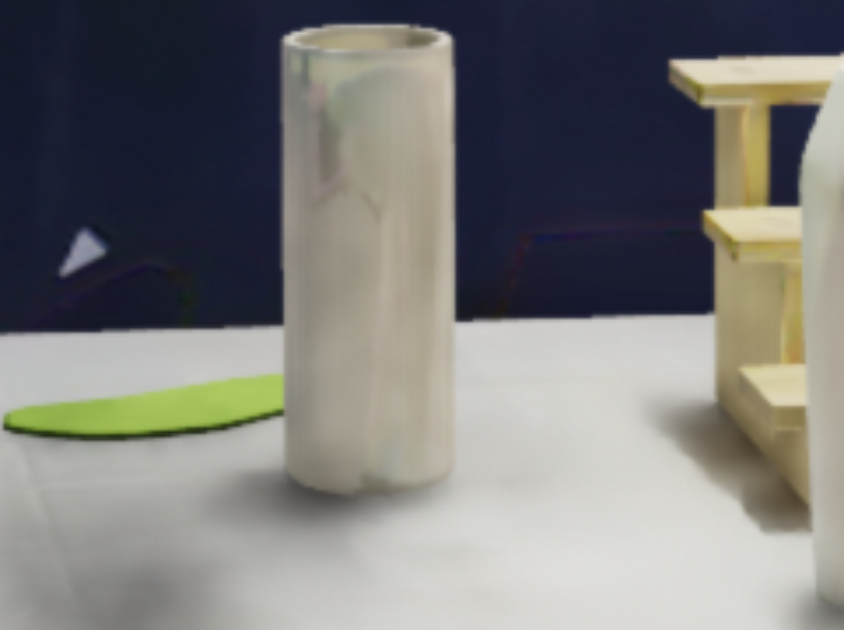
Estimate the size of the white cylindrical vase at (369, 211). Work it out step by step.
Real span: about 21.4 cm
Opposite edges: (369, 25), (369, 496)
Span in pixels = 496 - 25 = 471 px
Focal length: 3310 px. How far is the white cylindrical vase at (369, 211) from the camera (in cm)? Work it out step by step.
Distance from the camera = focal length * real span / span in pixels = 3310 * 21.4 / 471 = 150.4 cm
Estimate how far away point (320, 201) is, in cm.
146.4
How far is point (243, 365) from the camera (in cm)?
170.6
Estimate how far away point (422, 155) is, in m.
1.459
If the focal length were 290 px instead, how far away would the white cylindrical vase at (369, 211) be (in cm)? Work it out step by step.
Distance from the camera = focal length * real span / span in pixels = 290 * 21.4 / 471 = 13.2 cm
